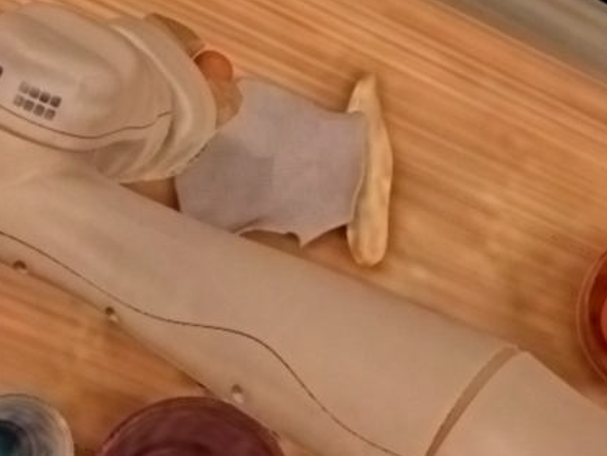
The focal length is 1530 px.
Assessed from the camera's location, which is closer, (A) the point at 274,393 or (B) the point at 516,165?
(A) the point at 274,393

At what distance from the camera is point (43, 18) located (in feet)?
2.550

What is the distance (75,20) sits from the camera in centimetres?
78.3

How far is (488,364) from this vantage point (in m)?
0.655

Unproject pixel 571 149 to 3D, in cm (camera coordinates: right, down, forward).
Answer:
(23.4, -6.8, 133.0)

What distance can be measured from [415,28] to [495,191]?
15.4cm

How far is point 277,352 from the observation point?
0.683 m

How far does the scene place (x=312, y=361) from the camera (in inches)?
26.55

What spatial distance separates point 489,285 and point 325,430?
2.077 ft

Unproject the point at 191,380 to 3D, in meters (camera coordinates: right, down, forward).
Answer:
(-0.087, 0.117, 1.193)

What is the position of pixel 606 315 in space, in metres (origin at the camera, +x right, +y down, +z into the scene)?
(0.253, 0.073, 1.280)

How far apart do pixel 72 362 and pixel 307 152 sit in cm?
24.7

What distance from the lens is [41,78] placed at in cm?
73.5

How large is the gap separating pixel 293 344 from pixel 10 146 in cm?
17.7

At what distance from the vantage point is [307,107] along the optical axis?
123.9cm

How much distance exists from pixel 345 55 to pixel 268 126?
0.325 ft

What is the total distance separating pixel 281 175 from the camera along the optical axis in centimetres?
121.7

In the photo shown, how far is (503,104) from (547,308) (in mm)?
178

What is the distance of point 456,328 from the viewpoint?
2.219ft

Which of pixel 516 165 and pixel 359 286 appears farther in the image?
pixel 516 165
